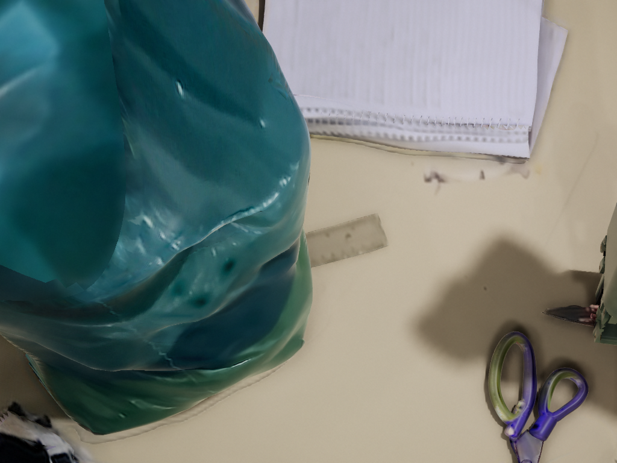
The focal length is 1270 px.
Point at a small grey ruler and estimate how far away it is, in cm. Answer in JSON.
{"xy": [358, 236], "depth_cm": 122.3}
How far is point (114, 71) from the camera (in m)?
0.990
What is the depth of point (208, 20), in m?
1.043
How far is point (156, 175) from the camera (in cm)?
94.2
